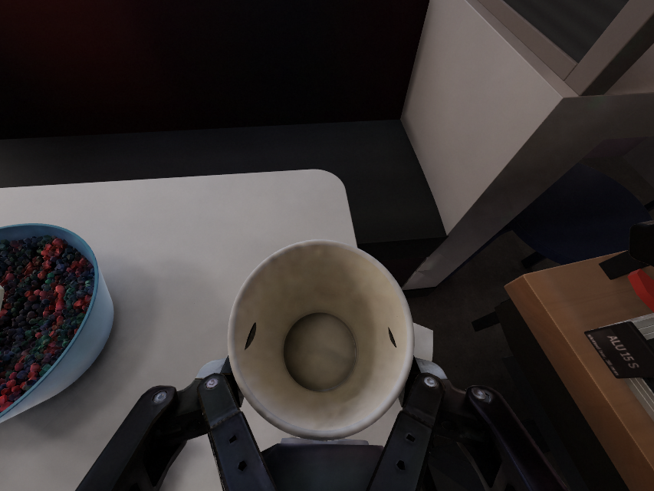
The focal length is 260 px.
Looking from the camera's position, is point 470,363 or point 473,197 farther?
point 470,363

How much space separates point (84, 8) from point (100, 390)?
798 mm

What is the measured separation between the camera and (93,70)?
63.5cm

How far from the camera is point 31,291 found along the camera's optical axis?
22.6cm

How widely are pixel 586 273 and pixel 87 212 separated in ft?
1.88

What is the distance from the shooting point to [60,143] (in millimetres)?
732

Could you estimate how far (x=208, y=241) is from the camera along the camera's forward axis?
30.7 cm

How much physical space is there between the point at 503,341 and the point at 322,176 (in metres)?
1.04

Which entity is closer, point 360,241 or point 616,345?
point 616,345

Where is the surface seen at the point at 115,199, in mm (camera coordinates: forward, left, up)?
(333, 282, 61)

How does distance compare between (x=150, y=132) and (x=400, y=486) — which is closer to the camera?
(x=400, y=486)

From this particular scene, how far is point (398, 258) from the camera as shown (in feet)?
2.38

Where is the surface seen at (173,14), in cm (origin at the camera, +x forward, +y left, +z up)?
(57.6, 35.1, 52.6)

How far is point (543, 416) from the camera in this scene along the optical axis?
77.9 centimetres

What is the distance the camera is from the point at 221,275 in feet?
0.94

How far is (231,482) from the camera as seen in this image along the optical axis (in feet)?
0.23

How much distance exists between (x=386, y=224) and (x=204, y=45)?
2.071ft
